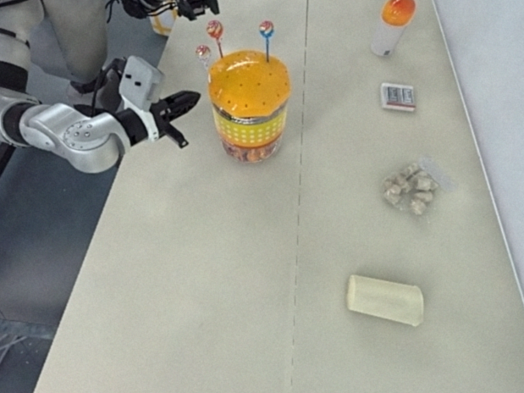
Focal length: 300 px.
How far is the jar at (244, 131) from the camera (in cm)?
60.0
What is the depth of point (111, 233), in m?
0.589
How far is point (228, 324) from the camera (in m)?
0.514
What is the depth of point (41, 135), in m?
0.368
